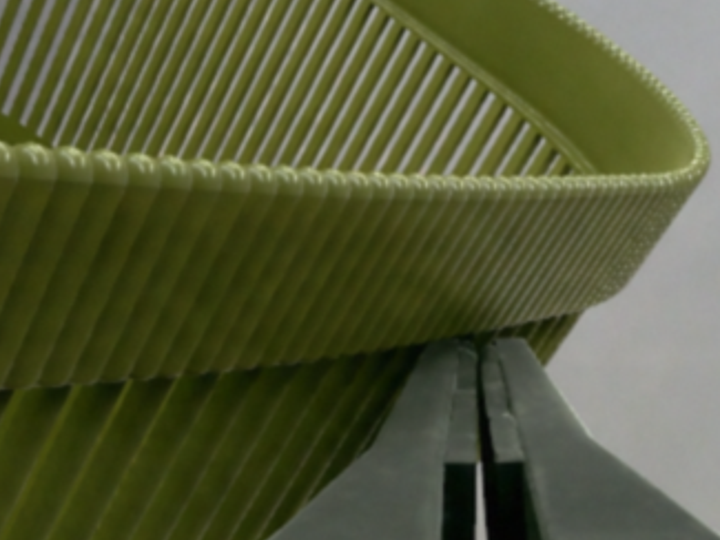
> Depth-wise, how much farther is the surface at <510, 164> than the surface at <566, 450>?
~138 millimeters
> What's the depth to the green basket seen at <78, 370>?
~99 millimeters
> The surface at <466, 423> — depth?
~112 millimeters
> how much further back is the surface at <3, 120> compared to the surface at <523, 215>
~203 millimeters
> Depth of the surface at <692, 122> from the viewer?
~198 millimeters
> Along the viewing direction, how far away is the surface at <311, 204>?
~103 millimeters
